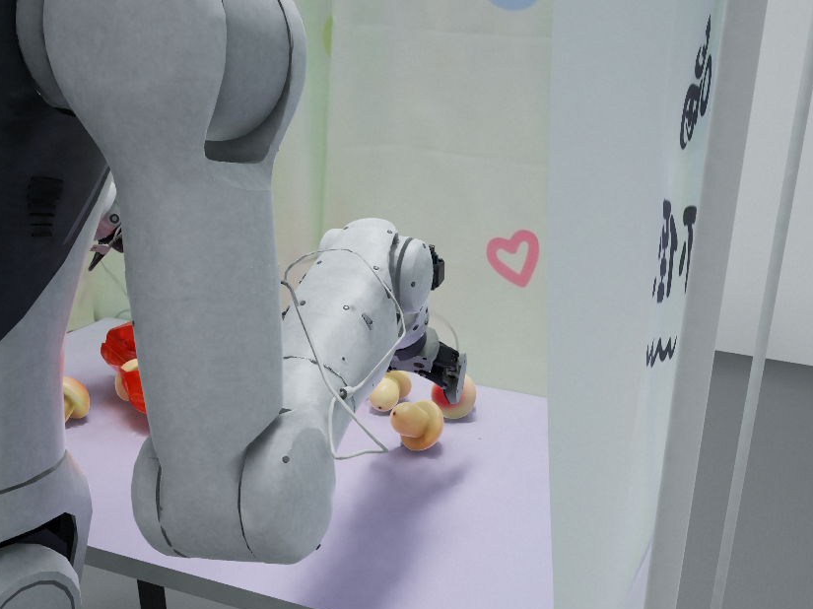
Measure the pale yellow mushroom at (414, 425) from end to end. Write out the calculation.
True size ≈ 6.4 cm
Opposite edges: (393, 428), (443, 422)
Size in pixels = sqrt((443 - 393)^2 + (428 - 422)^2) = 50 px
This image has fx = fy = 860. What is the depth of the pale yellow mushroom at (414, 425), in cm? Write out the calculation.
Distance from the camera = focal length * true size / size in pixels = 860 * 6.4 / 50 = 110.1 cm
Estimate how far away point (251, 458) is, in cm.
54.1
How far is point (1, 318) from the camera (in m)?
0.598
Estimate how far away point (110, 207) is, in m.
1.108
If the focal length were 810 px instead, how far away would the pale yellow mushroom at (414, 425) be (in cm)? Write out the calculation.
Distance from the camera = focal length * true size / size in pixels = 810 * 6.4 / 50 = 103.7 cm
